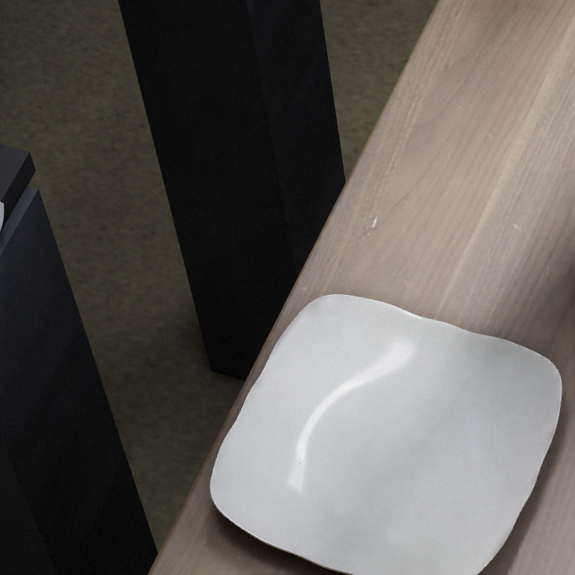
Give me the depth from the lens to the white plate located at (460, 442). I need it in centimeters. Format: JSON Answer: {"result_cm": 157}
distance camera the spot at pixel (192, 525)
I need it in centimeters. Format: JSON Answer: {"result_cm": 156}
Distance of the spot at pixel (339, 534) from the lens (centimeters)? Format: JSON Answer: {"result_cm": 153}
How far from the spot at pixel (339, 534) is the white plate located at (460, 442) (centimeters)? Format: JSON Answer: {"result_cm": 11}
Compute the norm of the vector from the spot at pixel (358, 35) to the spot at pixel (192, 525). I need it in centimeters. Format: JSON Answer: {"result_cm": 148}
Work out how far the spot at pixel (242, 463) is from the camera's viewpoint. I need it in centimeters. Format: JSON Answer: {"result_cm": 156}
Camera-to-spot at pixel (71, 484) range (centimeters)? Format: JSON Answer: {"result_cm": 197}
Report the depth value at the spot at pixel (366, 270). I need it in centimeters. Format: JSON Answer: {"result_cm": 167}
